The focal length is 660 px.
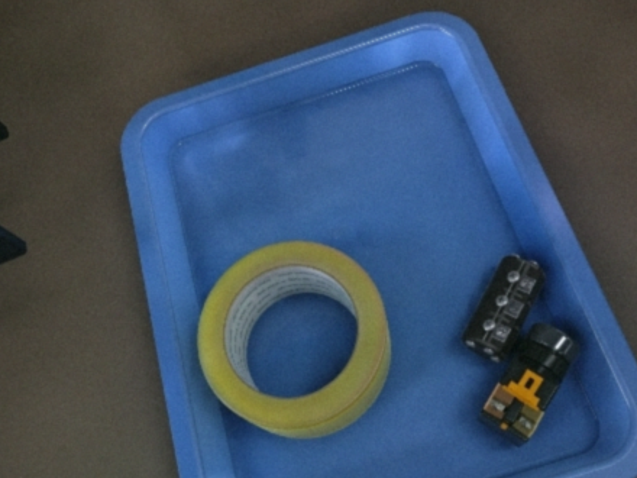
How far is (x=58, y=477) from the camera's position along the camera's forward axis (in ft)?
1.397

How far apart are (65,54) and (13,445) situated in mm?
321

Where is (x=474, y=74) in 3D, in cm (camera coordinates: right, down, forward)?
(10.6, -11.2, 44.9)

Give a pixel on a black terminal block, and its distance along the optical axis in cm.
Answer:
[492,320], 38.0 cm

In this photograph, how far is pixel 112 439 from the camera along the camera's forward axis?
429 millimetres

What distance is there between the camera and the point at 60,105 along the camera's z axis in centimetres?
54.4

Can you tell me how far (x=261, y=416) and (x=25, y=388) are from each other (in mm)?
196

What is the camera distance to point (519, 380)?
36.2cm

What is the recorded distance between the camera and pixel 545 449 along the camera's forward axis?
0.379 metres

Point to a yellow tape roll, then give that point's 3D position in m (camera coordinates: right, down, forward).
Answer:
[330,407], at (0.007, 0.092, 0.356)

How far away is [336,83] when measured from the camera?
491 mm

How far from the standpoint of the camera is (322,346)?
0.422 meters

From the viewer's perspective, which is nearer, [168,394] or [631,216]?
[168,394]

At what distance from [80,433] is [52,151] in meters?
0.227

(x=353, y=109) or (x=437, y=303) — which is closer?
(x=437, y=303)

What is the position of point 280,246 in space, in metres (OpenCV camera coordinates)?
(-0.023, 0.005, 0.398)

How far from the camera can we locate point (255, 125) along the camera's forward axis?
49.6 centimetres

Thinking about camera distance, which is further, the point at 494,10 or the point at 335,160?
the point at 494,10

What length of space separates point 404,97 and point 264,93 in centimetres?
10.3
